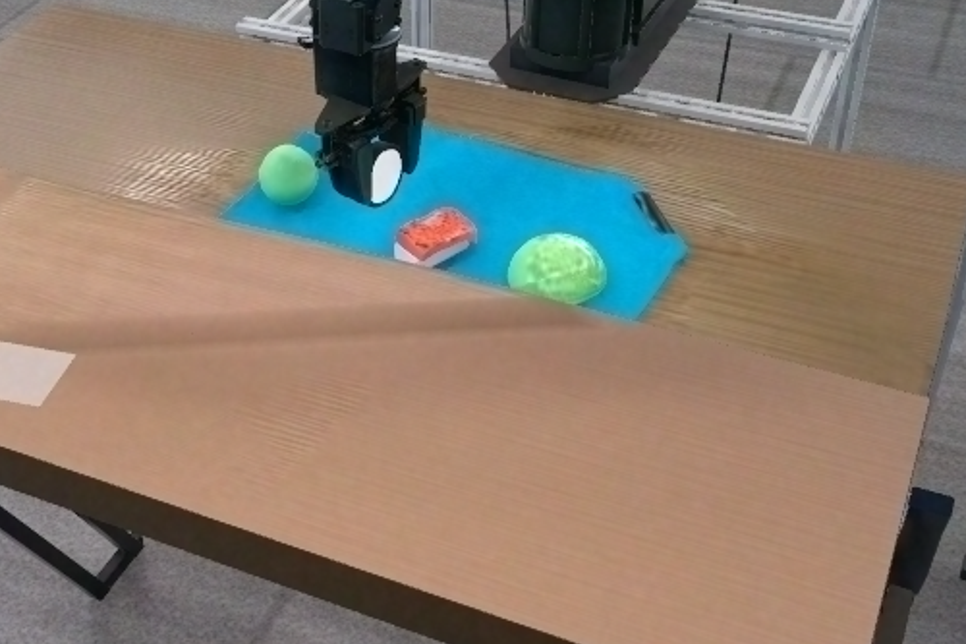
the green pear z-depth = 39.7in
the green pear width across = 1.6in
